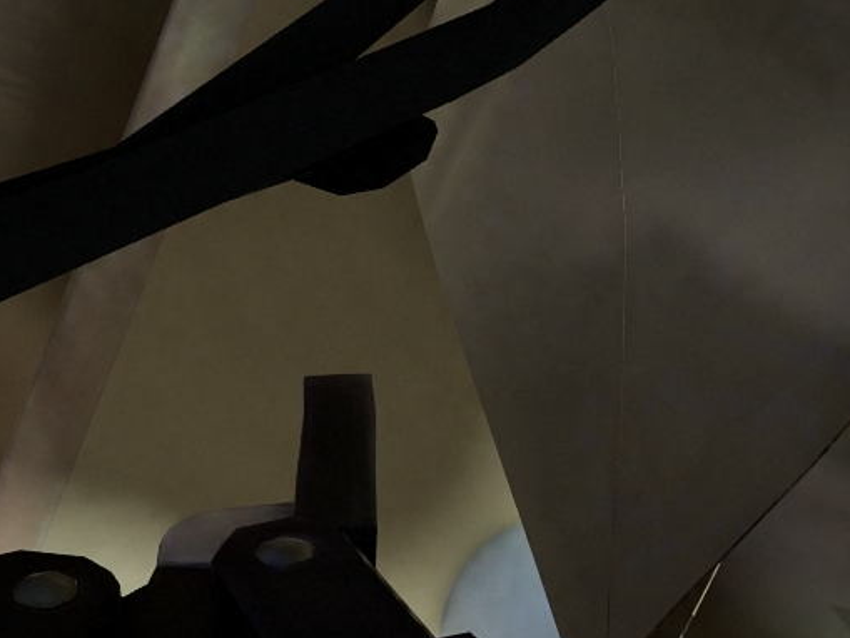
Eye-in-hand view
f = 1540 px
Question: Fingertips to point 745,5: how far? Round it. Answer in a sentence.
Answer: The fingertips are 19 centimetres from point 745,5.

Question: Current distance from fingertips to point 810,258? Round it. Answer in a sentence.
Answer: I'd put it at 10 centimetres.

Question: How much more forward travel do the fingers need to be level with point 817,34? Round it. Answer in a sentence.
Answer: It's 15 centimetres.

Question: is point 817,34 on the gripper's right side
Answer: yes

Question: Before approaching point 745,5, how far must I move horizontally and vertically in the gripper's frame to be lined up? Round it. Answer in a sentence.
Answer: You'd move 5 centimetres right and 2 centimetres up.

